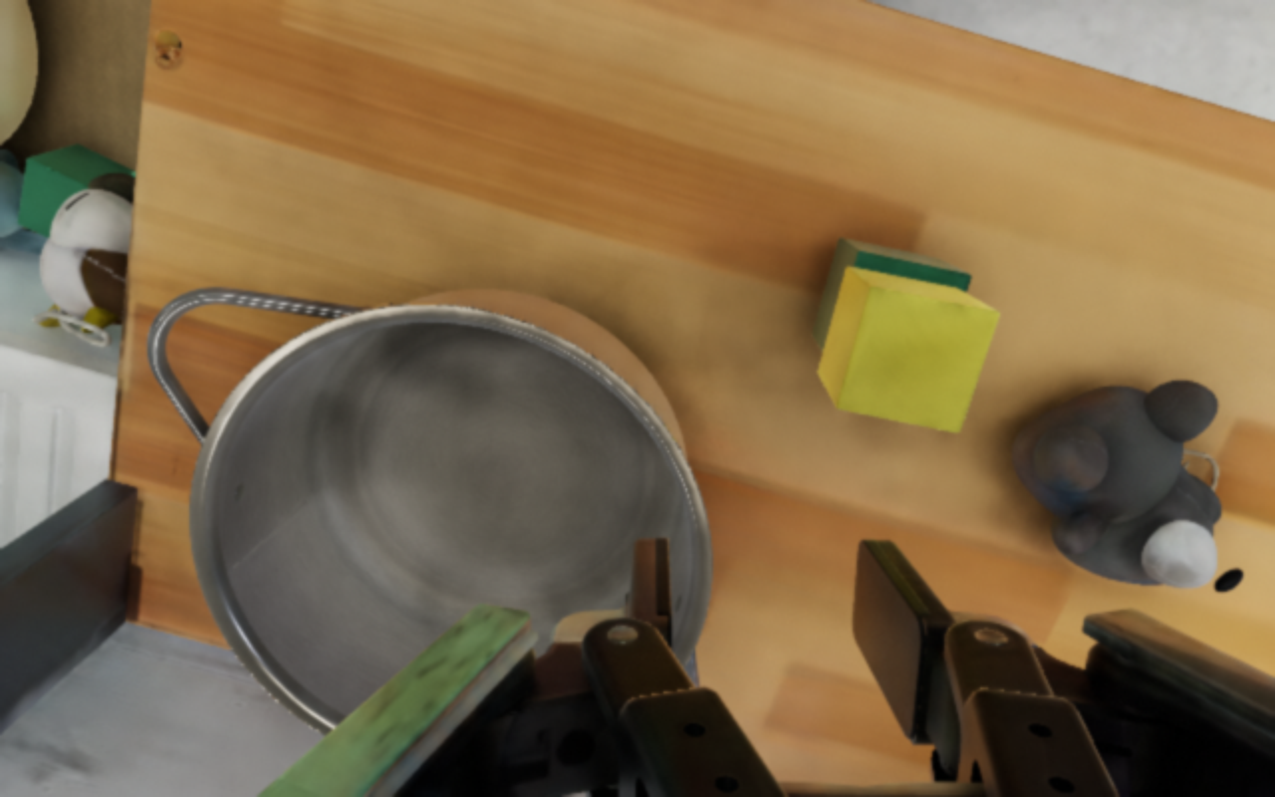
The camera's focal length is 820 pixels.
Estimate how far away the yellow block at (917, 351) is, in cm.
19.3
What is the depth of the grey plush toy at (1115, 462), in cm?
23.1
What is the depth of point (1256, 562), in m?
0.256
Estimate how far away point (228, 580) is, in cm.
21.1
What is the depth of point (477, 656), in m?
0.106
